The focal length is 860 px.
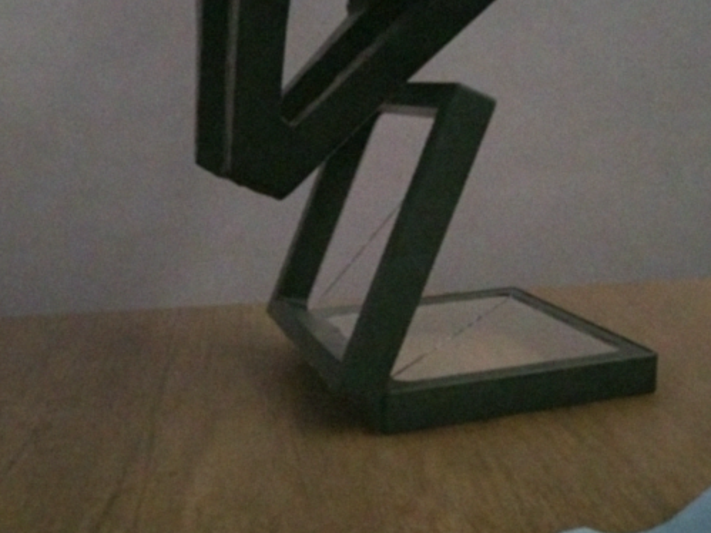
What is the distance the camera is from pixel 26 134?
33.9 centimetres

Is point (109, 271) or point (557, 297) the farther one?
point (109, 271)

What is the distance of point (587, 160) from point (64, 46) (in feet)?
0.722

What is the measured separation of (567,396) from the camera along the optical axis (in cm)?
20.0

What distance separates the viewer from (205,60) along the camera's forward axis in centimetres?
20.9

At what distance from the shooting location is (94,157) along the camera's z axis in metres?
0.345

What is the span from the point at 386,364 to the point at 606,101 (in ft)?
0.743

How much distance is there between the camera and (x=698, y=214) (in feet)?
1.257

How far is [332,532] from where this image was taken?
15.0cm

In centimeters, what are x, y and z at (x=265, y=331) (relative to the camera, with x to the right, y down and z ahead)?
(-2.8, 2.0, 26.6)

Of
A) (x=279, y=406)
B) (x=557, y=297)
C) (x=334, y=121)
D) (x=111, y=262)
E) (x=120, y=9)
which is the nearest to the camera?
(x=334, y=121)

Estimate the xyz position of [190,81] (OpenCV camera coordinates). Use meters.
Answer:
(-0.066, -0.074, 0.343)

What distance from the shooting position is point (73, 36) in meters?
0.333

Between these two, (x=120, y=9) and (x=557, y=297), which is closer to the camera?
(x=557, y=297)

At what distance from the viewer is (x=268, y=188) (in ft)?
0.601

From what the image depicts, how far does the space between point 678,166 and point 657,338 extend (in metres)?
0.152

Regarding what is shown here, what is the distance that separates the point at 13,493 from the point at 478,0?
0.452 ft
